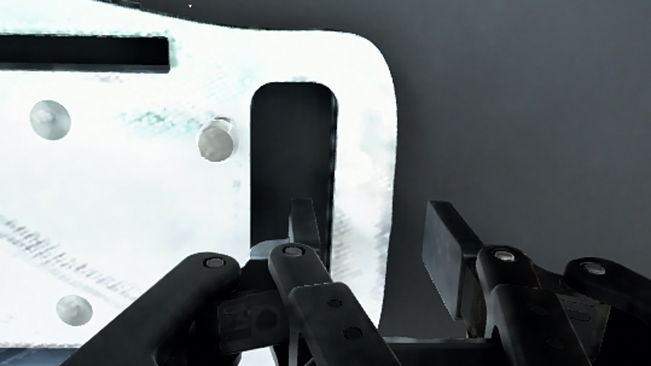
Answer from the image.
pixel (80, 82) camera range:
6 inches
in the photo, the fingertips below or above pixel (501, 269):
Above
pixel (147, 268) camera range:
7 inches
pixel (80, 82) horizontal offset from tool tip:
4 inches left
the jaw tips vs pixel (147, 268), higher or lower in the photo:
Higher
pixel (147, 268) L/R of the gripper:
Left
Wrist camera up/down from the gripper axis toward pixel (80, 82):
Up
